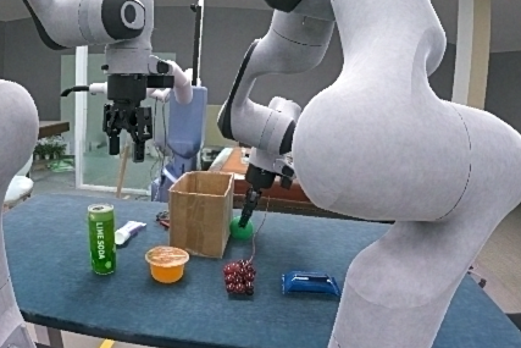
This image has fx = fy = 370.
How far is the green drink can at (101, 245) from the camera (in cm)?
78.7
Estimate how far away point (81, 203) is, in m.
1.204
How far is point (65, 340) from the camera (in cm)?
161.5
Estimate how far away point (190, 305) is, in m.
0.682
